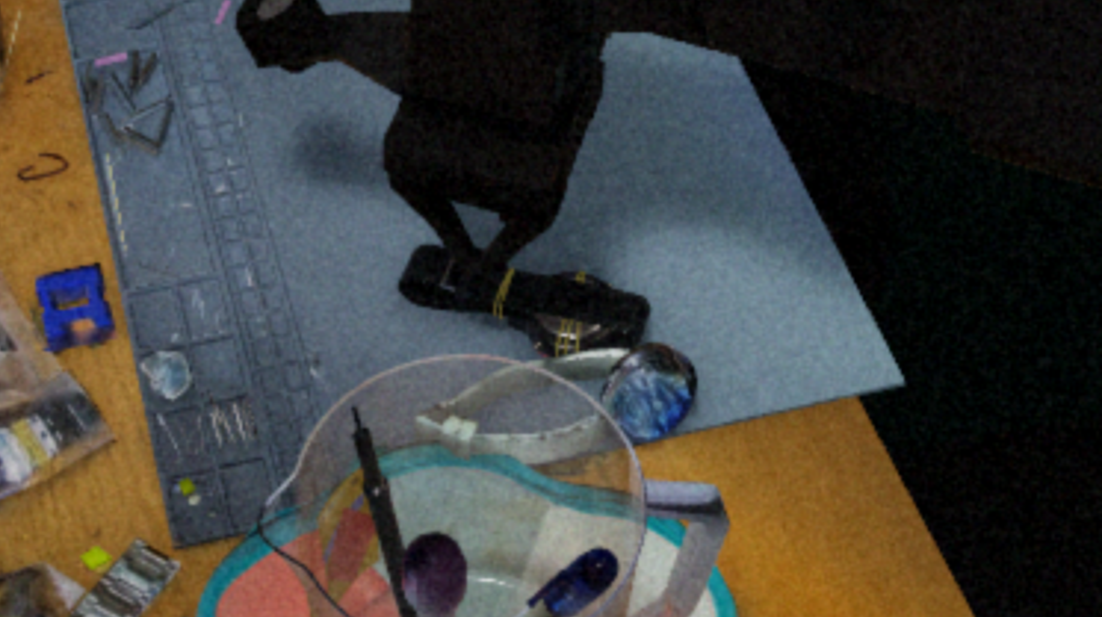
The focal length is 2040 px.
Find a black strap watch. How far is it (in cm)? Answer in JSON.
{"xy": [604, 323], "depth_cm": 89.5}
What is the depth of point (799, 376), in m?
0.901
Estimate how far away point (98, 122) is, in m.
1.021
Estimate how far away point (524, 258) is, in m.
0.950
